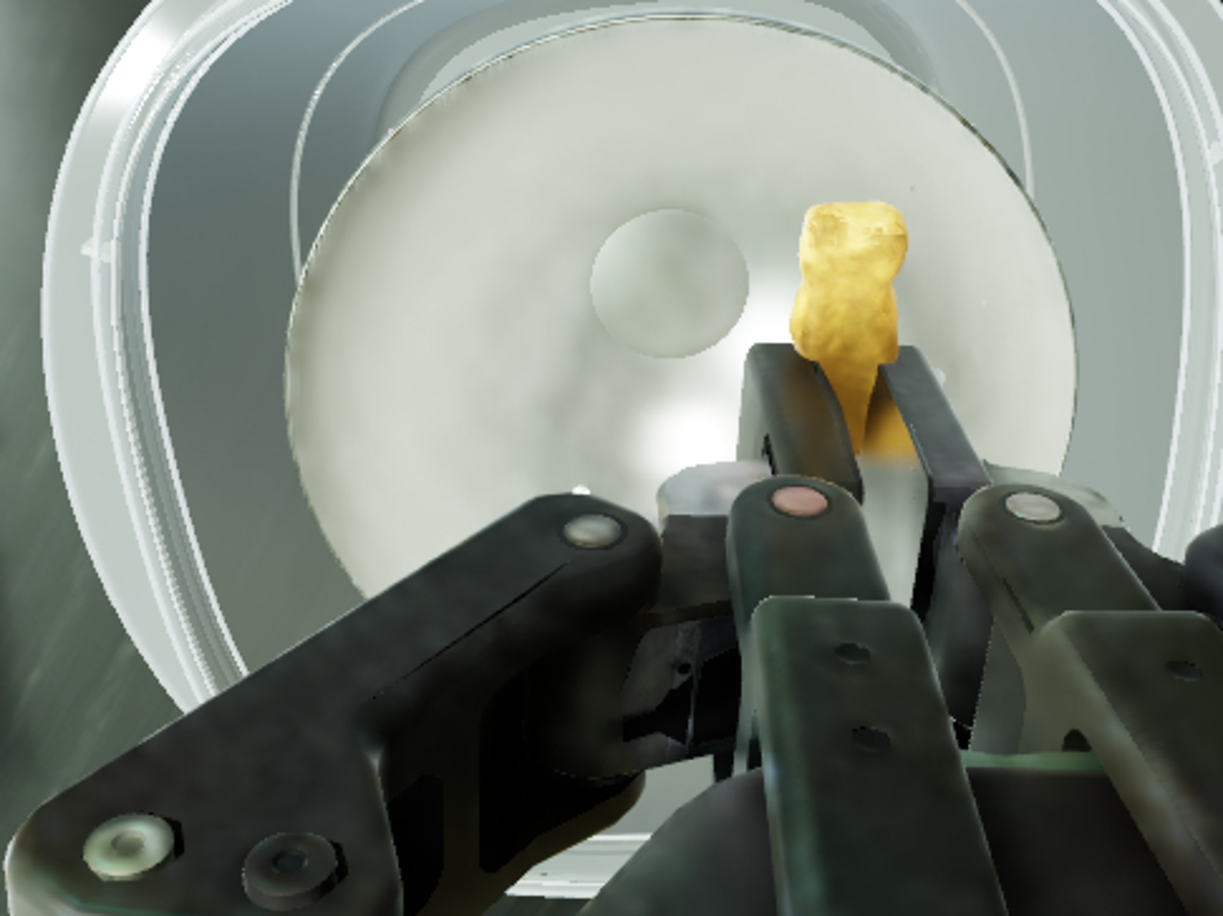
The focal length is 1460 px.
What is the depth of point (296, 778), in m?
0.09
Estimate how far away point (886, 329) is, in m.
0.16
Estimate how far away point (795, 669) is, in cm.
9.7
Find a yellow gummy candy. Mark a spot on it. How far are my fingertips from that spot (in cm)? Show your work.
Where the fingertips would meet: at (827, 429), depth ≈ 17.4 cm
Yellow gummy candy: at (858, 304), depth ≈ 15.8 cm
Ahead = object depth − fingertip depth = 15.8 − 17.4 = -1.6 cm
Right of the fingertips ≈ 0.1 cm
Down from the fingertips ≈ -1.4 cm
Straight-line distance = √(ahead² + right² + down²) = √((-1.6)² + 0.1² + (-1.4)²) = 2.1 cm
